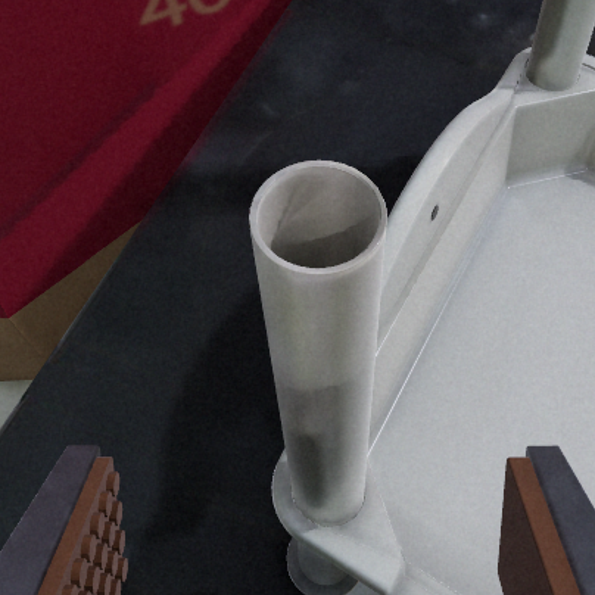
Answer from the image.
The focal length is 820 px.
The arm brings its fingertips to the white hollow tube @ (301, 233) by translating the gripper 0.4 centimetres to the left, 1.3 centimetres up and 7.1 centimetres forward.
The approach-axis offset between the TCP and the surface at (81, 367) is 28.1 centimetres.
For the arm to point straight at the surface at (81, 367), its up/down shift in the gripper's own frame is 14.4 centimetres down.
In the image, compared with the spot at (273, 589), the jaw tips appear higher.
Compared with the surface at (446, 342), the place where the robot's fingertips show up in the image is lower.
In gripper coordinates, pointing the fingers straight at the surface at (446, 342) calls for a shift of 6.0 centimetres to the right and 11.8 centimetres down.
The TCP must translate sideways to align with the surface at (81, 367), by 12.7 centimetres to the left.
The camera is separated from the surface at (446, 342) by 40.3 centimetres.
